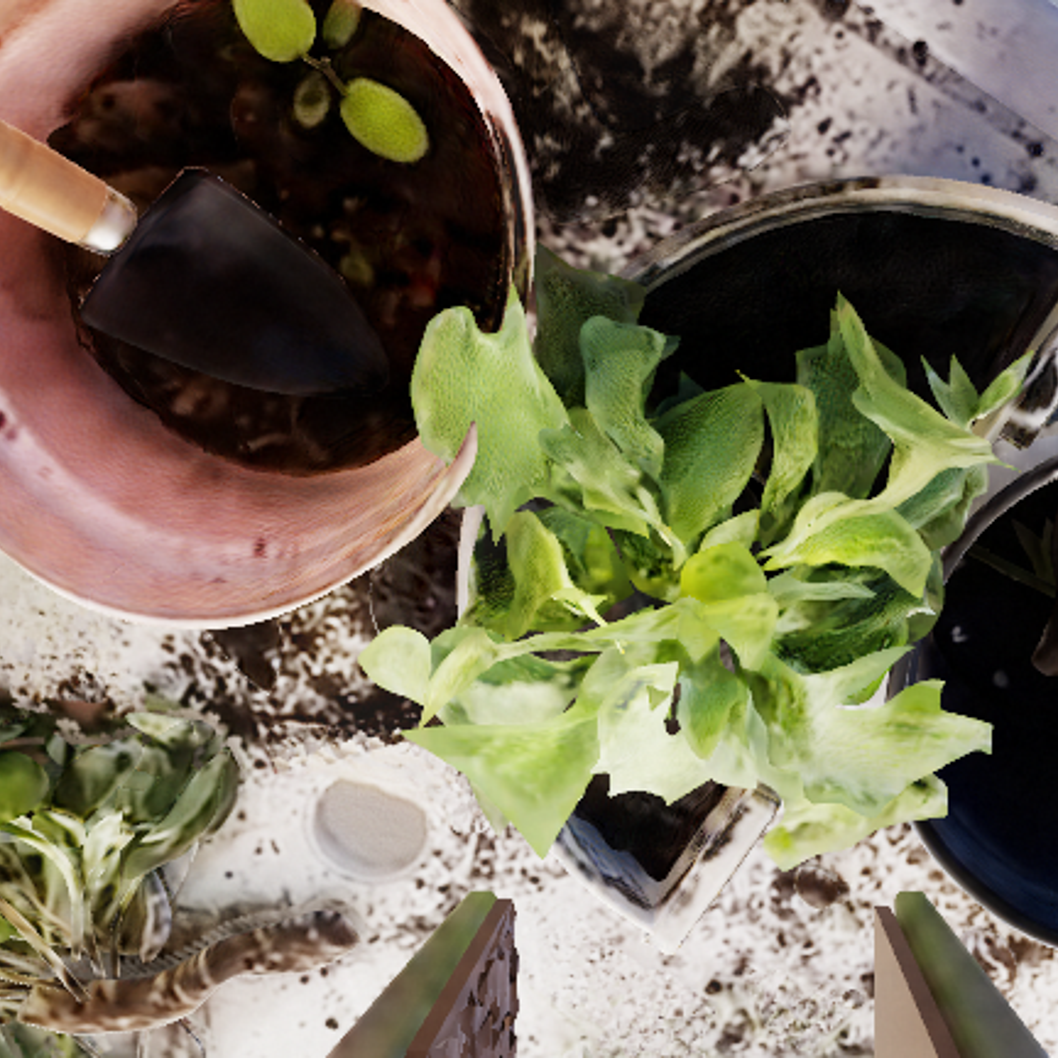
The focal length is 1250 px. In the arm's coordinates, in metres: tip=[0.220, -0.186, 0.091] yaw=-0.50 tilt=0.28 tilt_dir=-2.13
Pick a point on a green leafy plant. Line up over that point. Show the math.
Green leafy plant: pixel (787, 623)
Going straight down, the gripper lands at: (711, 695)
Gap right in the image: about 0.017 m
Gap up in the image: about -0.001 m
Image right, in the arm's axes = (cos(yaw), sin(yaw)) = (cos(-0.50), sin(-0.50)) = (0.878, -0.479)
Image up, in the arm's axes = (-sin(yaw), cos(yaw)) = (0.479, 0.878)
Move = gap right * image right + gap up * image up = 0.017 * (0.878, -0.479) + (-0.001) * (0.479, 0.878) = (0.014, -0.009) m
Target = tip + move = (0.220, -0.186) + (0.014, -0.009) = (0.234, -0.195) m
Length of the move = sqrt(0.014^2 + (-0.009)^2) = 0.017 m
Lined up already (within 0.02 m)? 0.017 < 0.02, so yes
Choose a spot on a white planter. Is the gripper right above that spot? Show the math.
White planter: pixel (1046, 304)
Going straight down, the gripper lands at: (711, 695)
Gap right in the image: about 0.078 m
Gap up in the image: about 0.069 m
Image right, in the arm's axes = (cos(yaw), sin(yaw)) = (cos(-0.50), sin(-0.50)) = (0.878, -0.479)
Image up, in the arm's axes = (-sin(yaw), cos(yaw)) = (0.479, 0.878)
Move = gap right * image right + gap up * image up = 0.078 * (0.878, -0.479) + 0.069 * (0.479, 0.878) = (0.102, 0.023) m
Target = tip + move = (0.220, -0.186) + (0.102, 0.023) = (0.322, -0.163) m
Length of the move = sqrt(0.102^2 + 0.023^2) = 0.105 m
Lined up (within 0.02 m)? 0.105 >= 0.02, so no
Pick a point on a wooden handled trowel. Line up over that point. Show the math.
Wooden handled trowel: pixel (204, 307)
Going straight down, the gripper lands at: (711, 695)
Gap right in the image: about -0.125 m
Gap up in the image: about 0.068 m
Image right, in the arm's axes = (cos(yaw), sin(yaw)) = (cos(-0.50), sin(-0.50)) = (0.878, -0.479)
Image up, in the arm's axes = (-sin(yaw), cos(yaw)) = (0.479, 0.878)
Move = gap right * image right + gap up * image up = -0.125 * (0.878, -0.479) + 0.068 * (0.479, 0.878) = (-0.077, 0.120) m
Target = tip + move = (0.220, -0.186) + (-0.077, 0.120) = (0.143, -0.066) m
Length of the move = sqrt((-0.077)^2 + 0.120^2) = 0.143 m
Lined up already (within 0.02 m)? 0.143 >= 0.02, so no
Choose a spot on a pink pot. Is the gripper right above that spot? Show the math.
Pink pot: pixel (67, 498)
Going straight down, the gripper lands at: (711, 695)
Gap right in the image: about -0.152 m
Gap up in the image: about 0.025 m
Image right, in the arm's axes = (cos(yaw), sin(yaw)) = (cos(-0.50), sin(-0.50)) = (0.878, -0.479)
Image up, in the arm's axes = (-sin(yaw), cos(yaw)) = (0.479, 0.878)
Move = gap right * image right + gap up * image up = -0.152 * (0.878, -0.479) + 0.025 * (0.479, 0.878) = (-0.121, 0.095) m
Target = tip + move = (0.220, -0.186) + (-0.121, 0.095) = (0.099, -0.091) m
Length of the move = sqrt((-0.121)^2 + 0.095^2) = 0.154 m
Lined up (within 0.02 m)? 0.154 >= 0.02, so no
